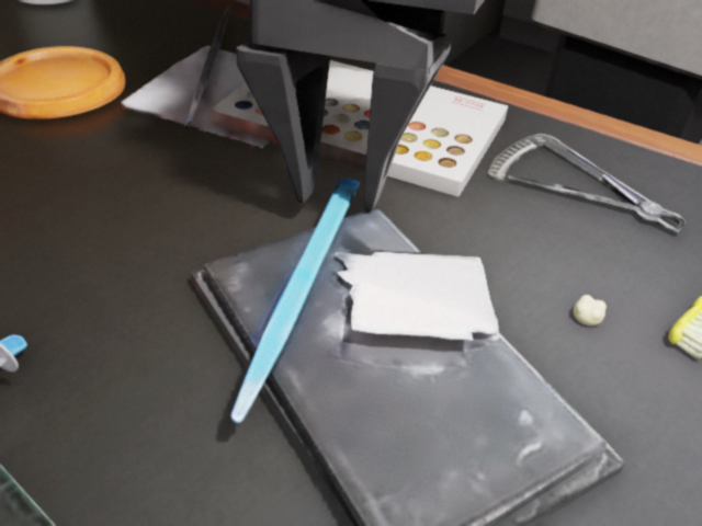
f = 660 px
Question: which one is more distant the metal caliper located at (x=648, y=207) or the thin dark rod located at (x=208, y=64)
Reply in plain English.
Answer: The thin dark rod, by depth.

Question: Determine whether the spot at (x=307, y=443) or the blue plastic spatula located at (x=306, y=264) is closer to the camera. Reply in plain English.
Answer: The spot at (x=307, y=443) is the nearer one.

Question: Okay, the spot at (x=105, y=102) versus the spot at (x=344, y=259): which one's closer to the camera? Reply in plain English.
Answer: The nearer one is the spot at (x=344, y=259).

